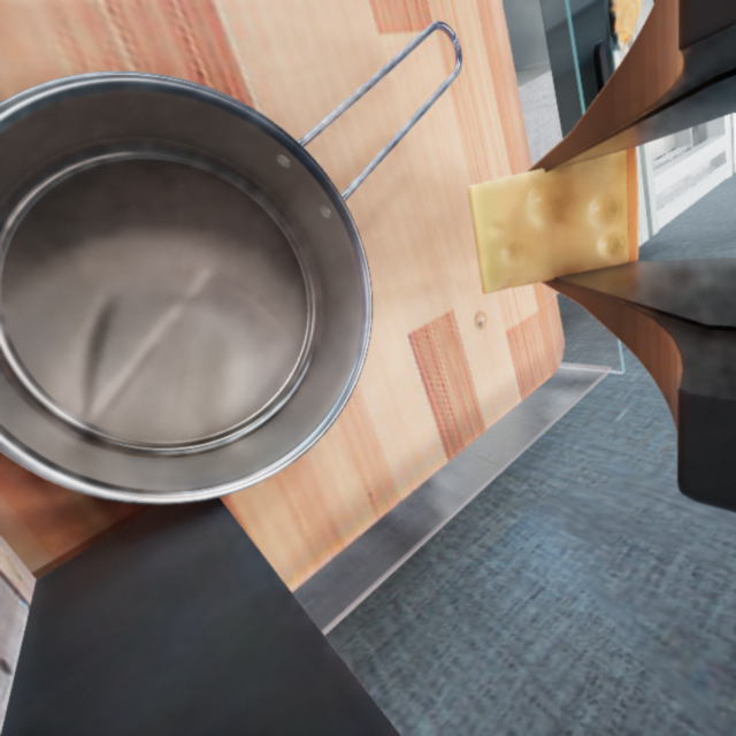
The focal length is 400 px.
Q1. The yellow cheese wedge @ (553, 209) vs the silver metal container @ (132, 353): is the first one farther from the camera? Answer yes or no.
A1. Yes.

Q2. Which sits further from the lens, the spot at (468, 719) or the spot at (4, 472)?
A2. The spot at (468, 719).

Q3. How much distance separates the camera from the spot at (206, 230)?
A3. 12.2 cm.

